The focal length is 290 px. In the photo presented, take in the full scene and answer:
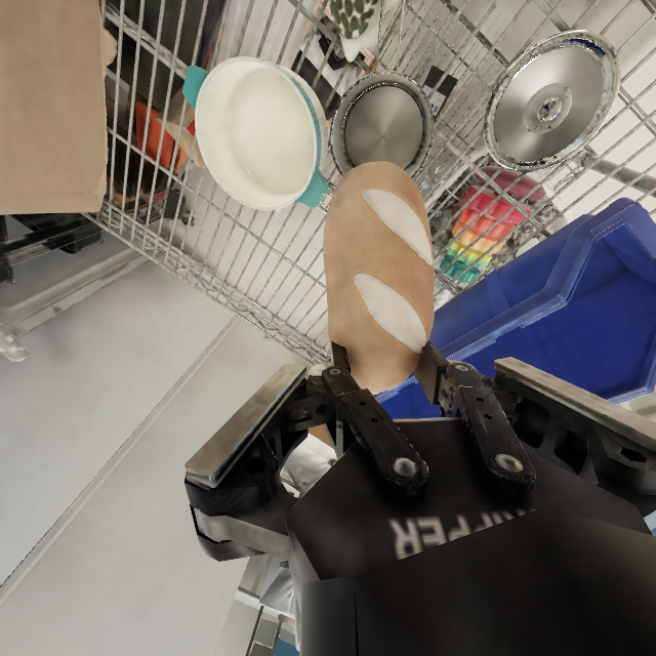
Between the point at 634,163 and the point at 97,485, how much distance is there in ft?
5.482

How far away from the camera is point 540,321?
14.41 inches

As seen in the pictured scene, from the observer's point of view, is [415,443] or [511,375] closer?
[415,443]

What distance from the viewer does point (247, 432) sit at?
0.084 m

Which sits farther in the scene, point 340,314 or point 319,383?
point 340,314

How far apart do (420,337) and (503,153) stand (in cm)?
25.3

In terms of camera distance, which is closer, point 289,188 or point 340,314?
point 340,314

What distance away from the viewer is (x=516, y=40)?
0.706 m

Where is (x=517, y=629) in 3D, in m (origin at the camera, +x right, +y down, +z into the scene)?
(0.021, 0.033, 0.032)

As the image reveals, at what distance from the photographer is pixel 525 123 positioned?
0.863 feet

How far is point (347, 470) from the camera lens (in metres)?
0.079

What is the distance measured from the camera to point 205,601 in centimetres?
74.1

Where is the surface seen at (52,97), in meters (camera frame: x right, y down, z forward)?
(-0.309, -0.258, 0.324)

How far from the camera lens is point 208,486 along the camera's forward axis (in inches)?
2.77

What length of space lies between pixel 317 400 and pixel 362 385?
1.84 inches

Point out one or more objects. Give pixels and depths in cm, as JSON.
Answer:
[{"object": "cream container", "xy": [279, 158], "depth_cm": 33.6}, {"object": "silver pot lid", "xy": [520, 114], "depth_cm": 26.1}, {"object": "silver metal pot", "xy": [403, 117], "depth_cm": 28.5}, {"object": "brown bread loaf", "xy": [401, 300], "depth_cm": 14.4}]

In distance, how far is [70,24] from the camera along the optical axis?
0.295 metres

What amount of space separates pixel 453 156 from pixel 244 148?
786 mm
